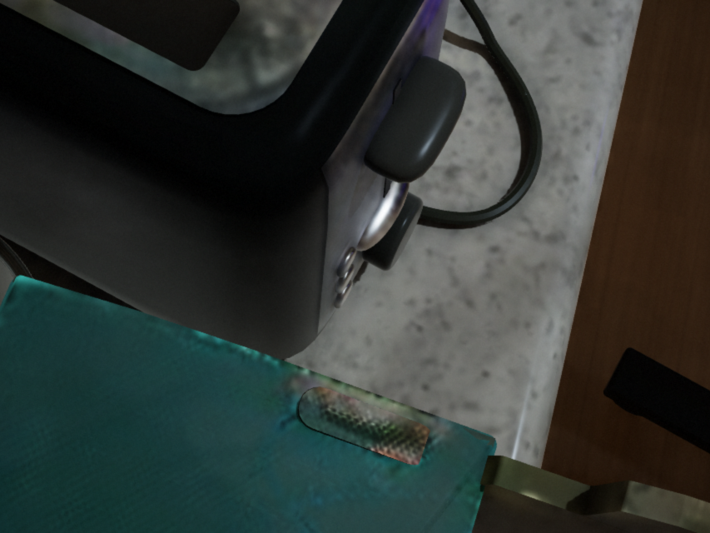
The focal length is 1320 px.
Q: Between the spot at pixel (570, 503) and the black cord near (427, 215), which is nearer the lens?
(A) the black cord near (427, 215) (B) the spot at pixel (570, 503)
A: B
Q: How long would a straight line from the spot at pixel (52, 68) to the black cord near (427, 215) be?
(A) 22.8 cm (B) 11.4 cm (C) 5.7 cm (D) 45.4 cm
A: A
Q: Any idea how far the spot at pixel (602, 399) is from the spot at pixel (260, 439)?
(A) 270.9 cm (B) 125.5 cm
A: B
Q: how much farther is the spot at pixel (602, 399) compared to the spot at pixel (372, 420)
(A) 121.2 cm (B) 67.5 cm
A: A
